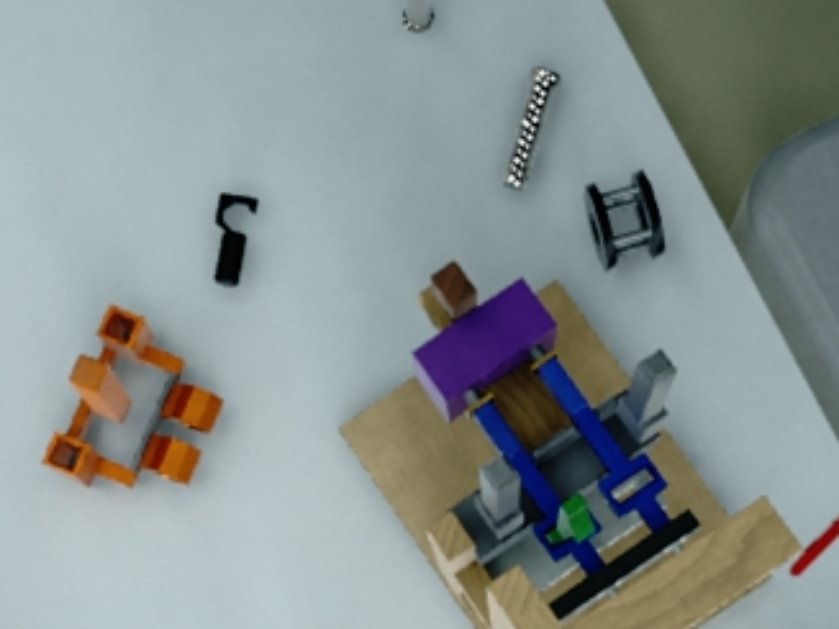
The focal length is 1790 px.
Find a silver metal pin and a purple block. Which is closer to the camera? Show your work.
Silver metal pin: at (524, 139), depth ≈ 84.8 cm
Purple block: at (509, 335), depth ≈ 69.0 cm
Compare the depths: 69.0 < 84.8
Closer: purple block
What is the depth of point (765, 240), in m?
1.338
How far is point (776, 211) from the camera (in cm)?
133.3
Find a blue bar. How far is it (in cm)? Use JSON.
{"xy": [583, 417], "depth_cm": 69.2}
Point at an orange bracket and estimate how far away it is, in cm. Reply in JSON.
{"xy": [196, 406], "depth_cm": 84.0}
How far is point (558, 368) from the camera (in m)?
0.693
